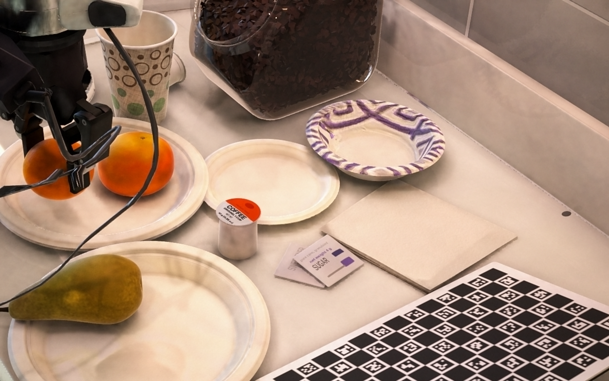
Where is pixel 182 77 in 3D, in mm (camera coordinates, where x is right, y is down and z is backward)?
(-146, -135, -1222)

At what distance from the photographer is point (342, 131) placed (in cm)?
115.8

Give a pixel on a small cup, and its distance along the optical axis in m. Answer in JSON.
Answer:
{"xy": [244, 225], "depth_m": 0.954}

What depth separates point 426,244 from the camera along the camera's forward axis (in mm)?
1009

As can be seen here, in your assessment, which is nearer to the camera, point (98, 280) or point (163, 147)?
point (98, 280)

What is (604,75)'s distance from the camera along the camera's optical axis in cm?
100.5

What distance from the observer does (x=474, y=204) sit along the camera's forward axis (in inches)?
42.31

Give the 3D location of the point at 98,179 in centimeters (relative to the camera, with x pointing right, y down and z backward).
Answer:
(-21.5, -1.1, -106.6)

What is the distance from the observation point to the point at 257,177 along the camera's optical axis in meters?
1.089

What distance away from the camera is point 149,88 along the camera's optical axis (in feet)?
3.669

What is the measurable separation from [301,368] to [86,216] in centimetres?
29.3

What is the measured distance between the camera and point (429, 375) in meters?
0.823

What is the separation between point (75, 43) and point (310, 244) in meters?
0.302

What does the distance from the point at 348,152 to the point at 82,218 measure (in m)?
0.306

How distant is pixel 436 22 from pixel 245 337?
0.481m

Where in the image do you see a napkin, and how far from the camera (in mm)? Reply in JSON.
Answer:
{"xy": [409, 233], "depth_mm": 1022}

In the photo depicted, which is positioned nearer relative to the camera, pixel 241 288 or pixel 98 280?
pixel 98 280

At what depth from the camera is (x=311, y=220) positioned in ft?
3.405

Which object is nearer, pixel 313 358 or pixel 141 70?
pixel 313 358
